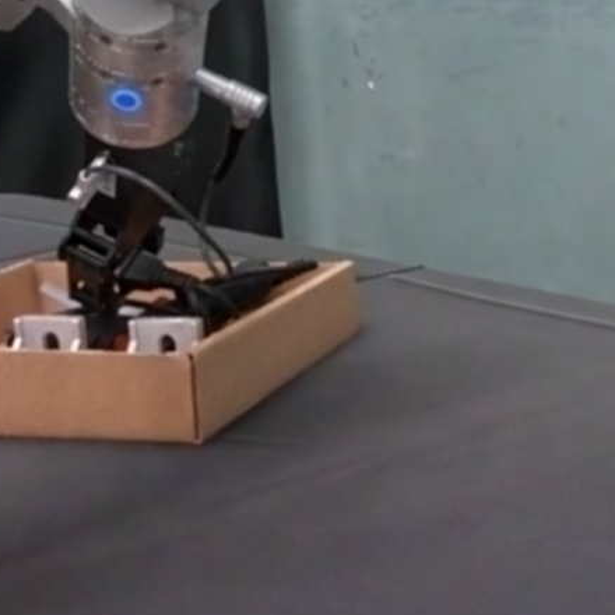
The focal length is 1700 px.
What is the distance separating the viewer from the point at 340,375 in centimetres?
84.2

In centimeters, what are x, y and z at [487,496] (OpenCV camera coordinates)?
(6.8, 7.2, 64.5)

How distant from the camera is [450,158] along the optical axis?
149.0 centimetres

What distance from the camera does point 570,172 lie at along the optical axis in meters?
1.373

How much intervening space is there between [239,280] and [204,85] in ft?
0.626

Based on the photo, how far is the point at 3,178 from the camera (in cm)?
171.0

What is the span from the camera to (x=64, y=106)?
1.690m

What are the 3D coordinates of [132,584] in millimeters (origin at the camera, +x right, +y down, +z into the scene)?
(-60, 95, 588)

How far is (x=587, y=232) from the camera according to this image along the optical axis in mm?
1371

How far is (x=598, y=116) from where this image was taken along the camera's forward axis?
1335mm

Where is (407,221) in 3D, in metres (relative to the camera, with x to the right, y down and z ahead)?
(0.092, -0.079, 1.557)

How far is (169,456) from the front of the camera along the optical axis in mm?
733

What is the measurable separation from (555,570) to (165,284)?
1.200 ft

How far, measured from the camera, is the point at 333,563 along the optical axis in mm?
589
